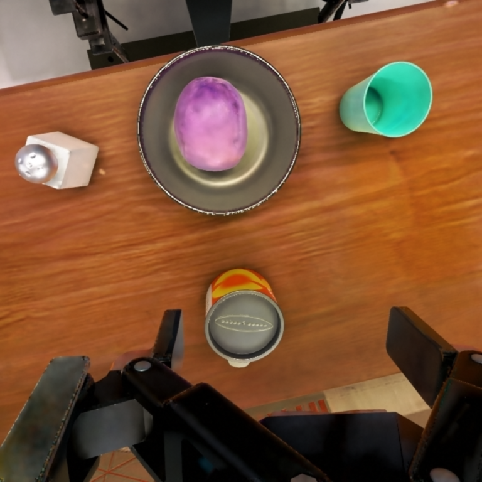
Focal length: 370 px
How do I reposition the tool tip sideways and up or down so it's aimed at the turquoise cup (millimetres)? Answer in JSON. Use signs: + is left and up.
Answer: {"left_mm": -112, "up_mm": 100}
How do I reposition the tool tip sideways and up or down so it's aimed at the white shaker (millimetres)? Answer in JSON. Positive means left and up.
Answer: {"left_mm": 143, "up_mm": 65}
How do I reposition the tool tip sideways and up or down so it's aimed at the point at (407, 25) (millimetres)? Answer in JSON. Use signs: + is left and up.
Answer: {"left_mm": -129, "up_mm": 168}
